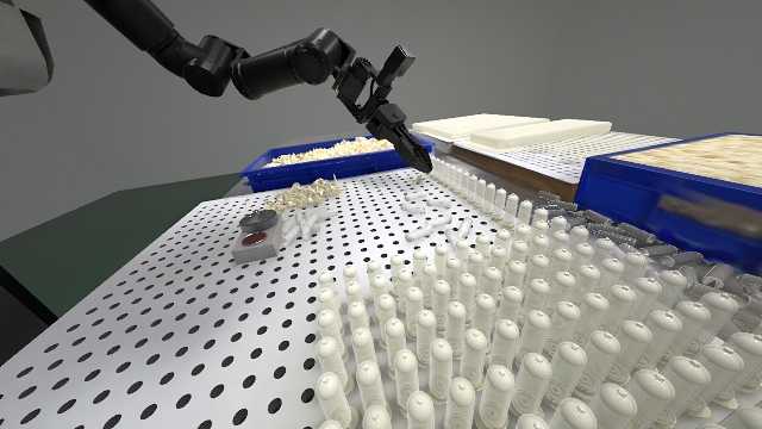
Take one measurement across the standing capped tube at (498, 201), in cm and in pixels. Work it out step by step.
Physical span ~ 5.5 cm
Edge pixels: (496, 222), (500, 188)
Apparent span = sqrt((500 - 496)**2 + (222 - 188)**2) = 34 px
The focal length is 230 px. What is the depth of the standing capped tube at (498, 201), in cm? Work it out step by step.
Depth = focal length * physical span / apparent span = 230 * 5.5 / 34 = 37.2 cm
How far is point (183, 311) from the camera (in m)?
0.268
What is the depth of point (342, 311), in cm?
24.4
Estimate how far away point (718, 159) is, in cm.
36.9
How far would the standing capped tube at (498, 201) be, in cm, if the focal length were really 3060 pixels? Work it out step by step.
Depth = focal length * physical span / apparent span = 3060 * 5.5 / 34 = 495.0 cm
